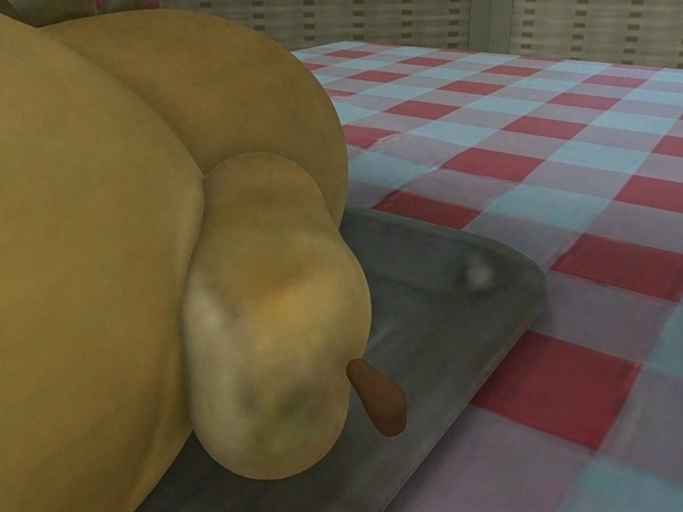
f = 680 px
**Question:** Work out which of the spot at (419, 417) and the spot at (175, 296) is closer to the camera.
**Answer:** spot at (175, 296)

**Question:** Length of the straight line joining the spot at (51, 391) and the spot at (419, 417) in cm? Just the number.
**Answer:** 7.7

**Question:** Please verify whether the lens is less than 30 cm from the spot at (451, 388).
**Answer:** Yes

**Question:** Camera-wise, the spot at (51, 391) or the spot at (239, 37), which is closer?
**Answer:** spot at (51, 391)

**Question:** Is the spot at (199, 347) in excess of 20 cm from the lens?
**Answer:** No

**Question:** Give me the range from the camera to the spot at (129, 190). Use cm. Just the number.
**Answer:** 9.3

**Question:** How long would a straight line from the spot at (239, 37) to the spot at (175, 296) be in cm? Just the number.
**Answer:** 8.5

